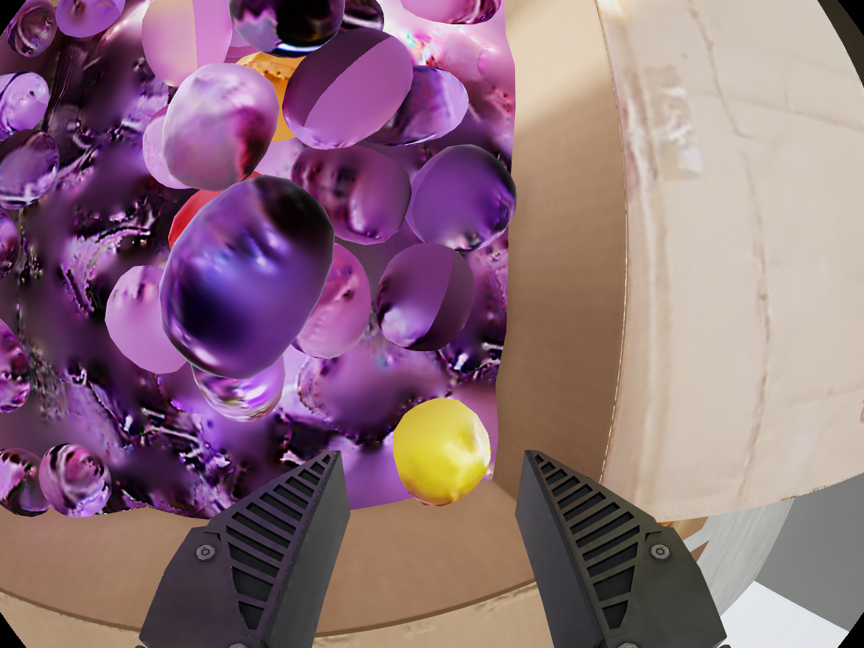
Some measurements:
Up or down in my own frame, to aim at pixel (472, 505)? Down.
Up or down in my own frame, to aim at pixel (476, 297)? Up.
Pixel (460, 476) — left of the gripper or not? No.
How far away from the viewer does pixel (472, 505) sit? Roughly 152mm.
